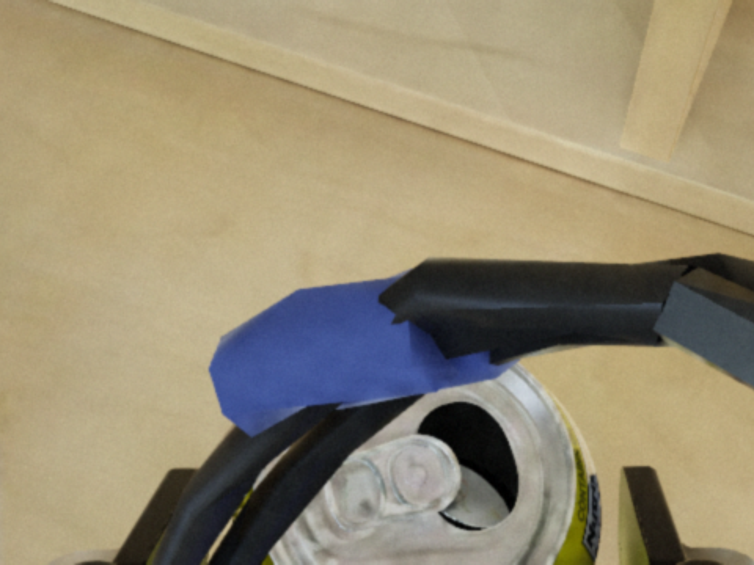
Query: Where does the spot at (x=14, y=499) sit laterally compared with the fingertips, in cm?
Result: Left: 12.0 cm
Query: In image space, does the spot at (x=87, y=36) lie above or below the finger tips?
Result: Above
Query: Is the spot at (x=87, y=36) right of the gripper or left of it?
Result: Left
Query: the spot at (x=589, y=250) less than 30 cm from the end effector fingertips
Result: Yes
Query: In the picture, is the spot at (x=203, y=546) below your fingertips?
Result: Yes
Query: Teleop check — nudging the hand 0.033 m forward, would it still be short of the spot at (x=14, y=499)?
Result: Yes
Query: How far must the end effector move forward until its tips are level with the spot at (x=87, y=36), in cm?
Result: 19.3 cm
